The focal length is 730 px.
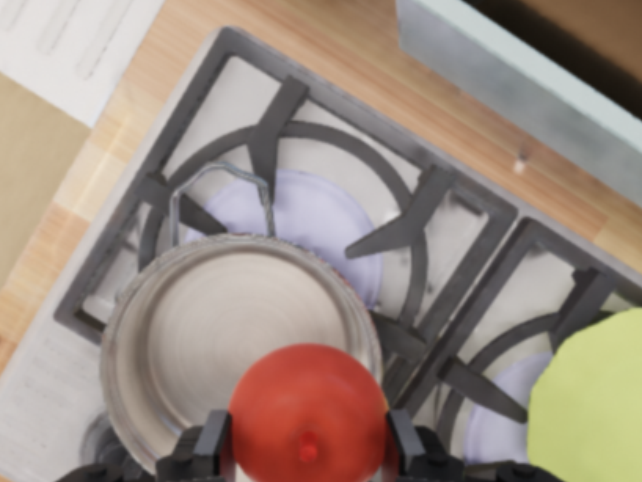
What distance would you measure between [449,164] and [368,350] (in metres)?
0.081

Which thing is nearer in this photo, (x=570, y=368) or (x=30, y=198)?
(x=570, y=368)

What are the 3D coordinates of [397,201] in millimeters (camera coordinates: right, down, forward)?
(30, -15, 281)

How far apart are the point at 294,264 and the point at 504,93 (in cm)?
11.0

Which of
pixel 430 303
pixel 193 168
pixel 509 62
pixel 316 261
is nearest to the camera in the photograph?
pixel 509 62

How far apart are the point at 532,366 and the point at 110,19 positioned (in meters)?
0.223

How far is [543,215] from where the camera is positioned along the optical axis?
0.301 m

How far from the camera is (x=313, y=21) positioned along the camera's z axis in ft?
0.973

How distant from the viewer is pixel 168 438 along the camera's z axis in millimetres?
275

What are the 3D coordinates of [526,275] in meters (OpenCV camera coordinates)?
(0.084, 0.014, 0.299)

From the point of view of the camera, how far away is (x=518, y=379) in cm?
30.0

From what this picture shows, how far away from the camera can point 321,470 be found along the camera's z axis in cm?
19.2

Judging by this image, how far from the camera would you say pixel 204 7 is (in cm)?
29.5

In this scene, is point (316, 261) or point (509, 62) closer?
point (509, 62)

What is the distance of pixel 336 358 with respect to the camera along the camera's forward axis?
199 mm

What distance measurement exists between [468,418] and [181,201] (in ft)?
0.491

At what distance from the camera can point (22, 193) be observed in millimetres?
393
